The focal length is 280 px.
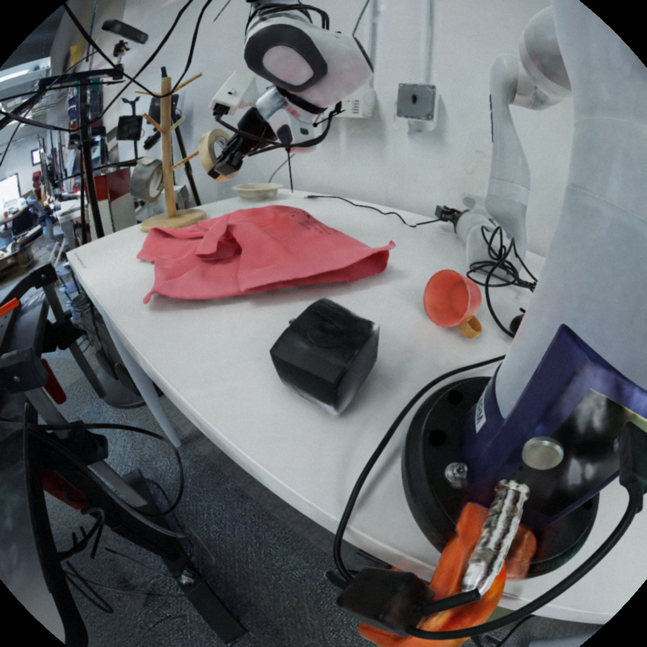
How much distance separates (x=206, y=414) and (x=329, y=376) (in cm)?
9.3

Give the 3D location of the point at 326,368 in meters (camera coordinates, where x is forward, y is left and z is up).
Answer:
(0.158, -0.002, -0.025)

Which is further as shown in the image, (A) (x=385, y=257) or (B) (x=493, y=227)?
(B) (x=493, y=227)

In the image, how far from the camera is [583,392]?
63mm

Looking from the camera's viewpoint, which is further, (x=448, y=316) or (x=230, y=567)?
(x=230, y=567)

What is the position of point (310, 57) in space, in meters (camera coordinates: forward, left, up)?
(0.233, 0.015, 0.317)

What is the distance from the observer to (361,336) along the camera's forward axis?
0.567ft

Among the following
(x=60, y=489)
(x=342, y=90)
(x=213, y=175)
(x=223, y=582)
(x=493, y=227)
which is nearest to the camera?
(x=60, y=489)

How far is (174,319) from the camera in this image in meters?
0.265

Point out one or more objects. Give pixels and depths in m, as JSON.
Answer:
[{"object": "red shirt", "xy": [210, 252], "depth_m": 0.331}, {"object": "cream bowl", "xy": [256, 189], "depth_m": 0.717}, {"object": "wooden mug tree", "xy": [164, 220], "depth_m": 0.542}, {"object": "beige masking tape roll", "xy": [206, 158], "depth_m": 0.444}, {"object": "red toy cup", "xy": [450, 303], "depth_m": 0.308}, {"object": "grey duct tape roll", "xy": [146, 184], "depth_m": 0.475}]

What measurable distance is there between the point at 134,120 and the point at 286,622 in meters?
2.373

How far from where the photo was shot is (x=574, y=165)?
0.064 meters

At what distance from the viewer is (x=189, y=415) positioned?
19.6 cm

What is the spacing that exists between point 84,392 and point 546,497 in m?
1.537

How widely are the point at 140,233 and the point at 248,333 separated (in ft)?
1.553

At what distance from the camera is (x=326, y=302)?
20.2cm

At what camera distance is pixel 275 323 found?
0.269 meters

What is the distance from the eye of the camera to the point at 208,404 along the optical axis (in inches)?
7.29
